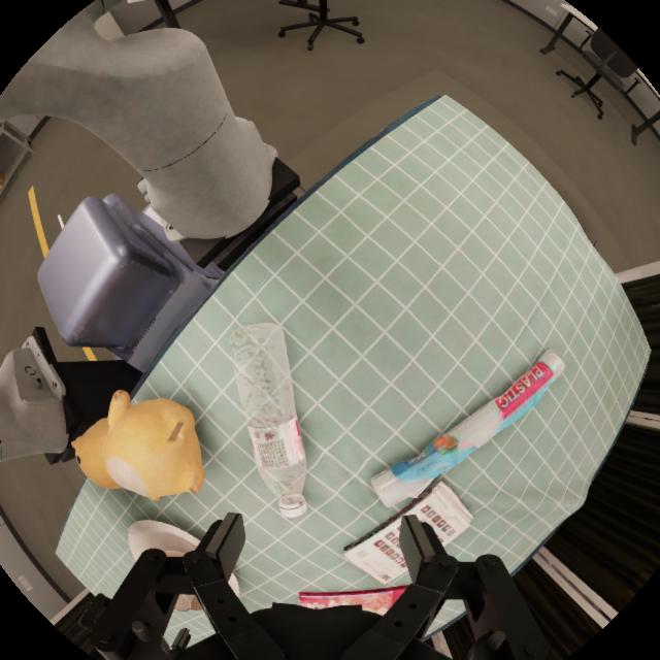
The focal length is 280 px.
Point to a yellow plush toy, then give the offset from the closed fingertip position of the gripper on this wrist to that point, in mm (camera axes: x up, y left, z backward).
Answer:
(119,447), offset (-13, 212, -84)

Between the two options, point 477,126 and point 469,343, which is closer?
point 469,343

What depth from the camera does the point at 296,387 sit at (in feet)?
1.051

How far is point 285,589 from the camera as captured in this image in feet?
0.980

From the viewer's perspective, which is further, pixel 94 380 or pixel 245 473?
pixel 94 380

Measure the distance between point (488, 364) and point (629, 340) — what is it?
382 mm

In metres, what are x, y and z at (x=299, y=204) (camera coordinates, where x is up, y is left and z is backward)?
(0.162, 0.039, -0.336)

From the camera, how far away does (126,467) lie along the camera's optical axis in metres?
0.205

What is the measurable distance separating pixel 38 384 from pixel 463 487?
2.181 feet

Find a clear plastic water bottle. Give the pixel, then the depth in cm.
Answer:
(283, 476), 25.9 cm

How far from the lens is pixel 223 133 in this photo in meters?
0.190

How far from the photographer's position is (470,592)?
0.067 m

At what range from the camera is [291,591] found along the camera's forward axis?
0.298m

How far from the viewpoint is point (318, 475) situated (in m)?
0.312

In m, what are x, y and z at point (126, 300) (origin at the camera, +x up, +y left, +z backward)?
(0.049, 0.337, -0.375)

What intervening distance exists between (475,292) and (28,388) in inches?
26.99

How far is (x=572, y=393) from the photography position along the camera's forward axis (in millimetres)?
315

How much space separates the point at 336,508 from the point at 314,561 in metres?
0.106

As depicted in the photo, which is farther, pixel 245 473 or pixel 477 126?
pixel 477 126
